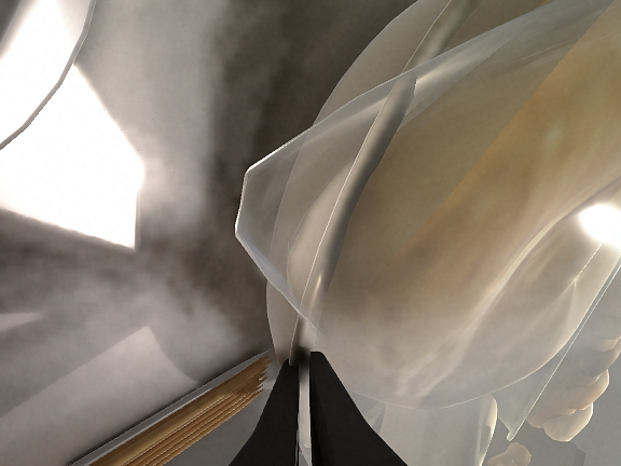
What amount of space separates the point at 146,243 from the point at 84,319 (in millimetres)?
23

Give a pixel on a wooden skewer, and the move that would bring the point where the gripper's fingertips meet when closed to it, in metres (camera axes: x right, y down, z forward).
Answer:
(208,400), offset (-0.033, 0.021, 0.031)

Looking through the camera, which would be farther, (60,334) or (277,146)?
(277,146)

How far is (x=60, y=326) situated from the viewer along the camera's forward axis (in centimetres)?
8.9

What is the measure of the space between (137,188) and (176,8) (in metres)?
0.038

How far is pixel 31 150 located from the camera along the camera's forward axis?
7.0 cm

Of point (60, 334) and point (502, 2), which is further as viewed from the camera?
point (502, 2)

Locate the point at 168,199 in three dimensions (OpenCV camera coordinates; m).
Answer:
(-0.035, -0.008, 0.099)

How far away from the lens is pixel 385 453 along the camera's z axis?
6.5cm

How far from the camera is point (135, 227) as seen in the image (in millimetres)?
94

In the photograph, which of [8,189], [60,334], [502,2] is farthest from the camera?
[502,2]

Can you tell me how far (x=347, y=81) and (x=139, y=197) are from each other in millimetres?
61

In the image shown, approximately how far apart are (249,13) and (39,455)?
12.0 cm

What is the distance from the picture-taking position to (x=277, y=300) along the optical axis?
0.118 metres

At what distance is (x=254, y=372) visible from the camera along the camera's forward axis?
6.24 inches

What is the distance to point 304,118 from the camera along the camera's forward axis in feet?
0.417

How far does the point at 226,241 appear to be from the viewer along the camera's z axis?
0.122m

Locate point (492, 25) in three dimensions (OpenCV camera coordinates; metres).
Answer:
(0.072, -0.083, 0.174)
